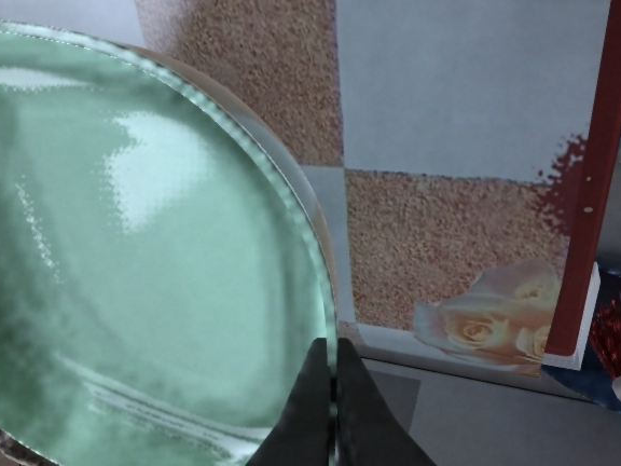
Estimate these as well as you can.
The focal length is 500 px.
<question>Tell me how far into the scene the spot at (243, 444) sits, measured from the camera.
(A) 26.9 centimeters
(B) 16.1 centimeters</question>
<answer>(B) 16.1 centimeters</answer>
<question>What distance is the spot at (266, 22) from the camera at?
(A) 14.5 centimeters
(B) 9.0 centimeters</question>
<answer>(A) 14.5 centimeters</answer>
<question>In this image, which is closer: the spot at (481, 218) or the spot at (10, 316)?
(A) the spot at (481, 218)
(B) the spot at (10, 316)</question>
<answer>(A) the spot at (481, 218)</answer>
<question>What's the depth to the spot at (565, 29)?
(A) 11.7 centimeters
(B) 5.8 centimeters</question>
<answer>(A) 11.7 centimeters</answer>
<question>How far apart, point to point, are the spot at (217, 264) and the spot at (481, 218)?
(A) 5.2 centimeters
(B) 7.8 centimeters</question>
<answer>(B) 7.8 centimeters</answer>
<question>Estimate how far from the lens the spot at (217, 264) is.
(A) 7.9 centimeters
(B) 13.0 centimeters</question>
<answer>(B) 13.0 centimeters</answer>
